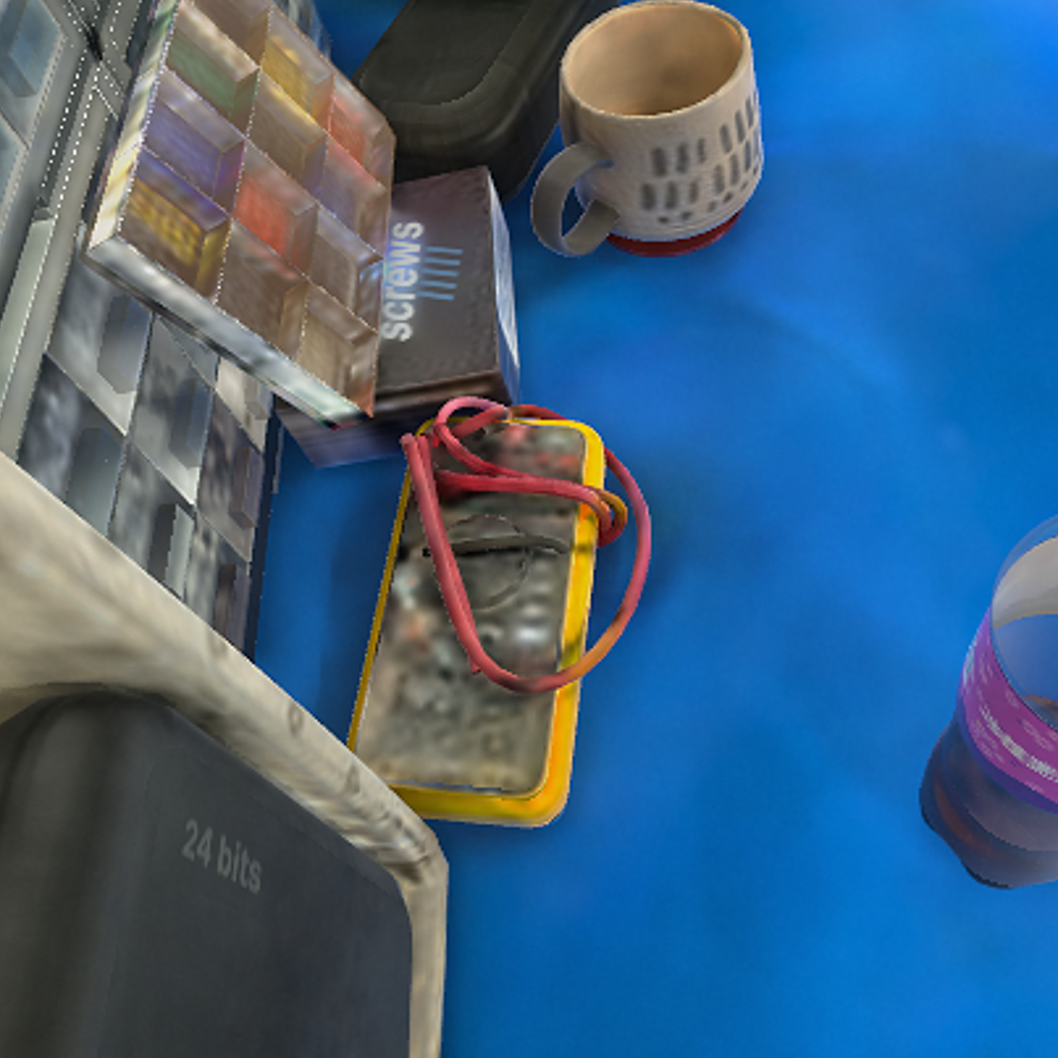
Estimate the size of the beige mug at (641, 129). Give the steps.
True size: about 12.1 cm
Endpoints: (630, 3), (652, 241)
Size in pixels = sqrt((652 - 630)^2 + (241 - 3)^2) = 239 px
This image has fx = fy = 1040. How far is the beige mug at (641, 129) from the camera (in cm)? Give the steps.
Distance from the camera = focal length * true size / size in pixels = 1040 * 12.1 / 239 = 52.7 cm
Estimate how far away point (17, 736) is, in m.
0.217
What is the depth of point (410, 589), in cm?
42.7
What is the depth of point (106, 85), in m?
0.412
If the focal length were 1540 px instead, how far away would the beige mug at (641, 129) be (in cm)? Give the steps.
Distance from the camera = focal length * true size / size in pixels = 1540 * 12.1 / 239 = 78.0 cm
